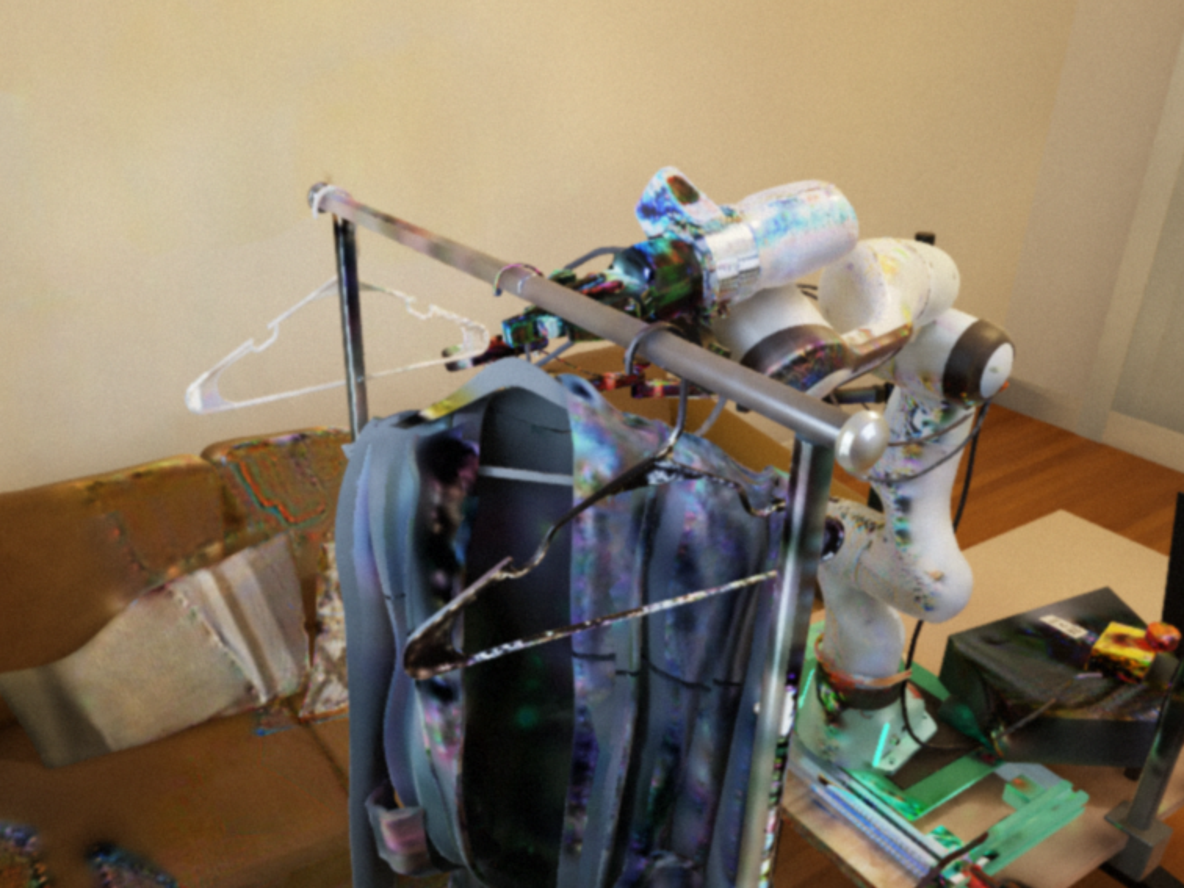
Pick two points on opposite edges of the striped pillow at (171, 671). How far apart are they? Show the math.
Real size ≈ 29.1 cm
Edges: (138, 596), (195, 726)
Size in the image = sqrt((195 - 138)^2 + (726 - 596)^2) = 142 px
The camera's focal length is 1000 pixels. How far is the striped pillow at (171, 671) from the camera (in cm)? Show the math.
Distance = focal length * real size / size in the image = 1000 * 29.1 / 142 = 204.9 cm
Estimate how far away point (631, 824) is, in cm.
98.7
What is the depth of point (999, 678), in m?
1.52
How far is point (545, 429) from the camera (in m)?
0.90
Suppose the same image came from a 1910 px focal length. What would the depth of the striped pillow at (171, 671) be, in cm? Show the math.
Distance = focal length * real size / size in the image = 1910 * 29.1 / 142 = 391.4 cm
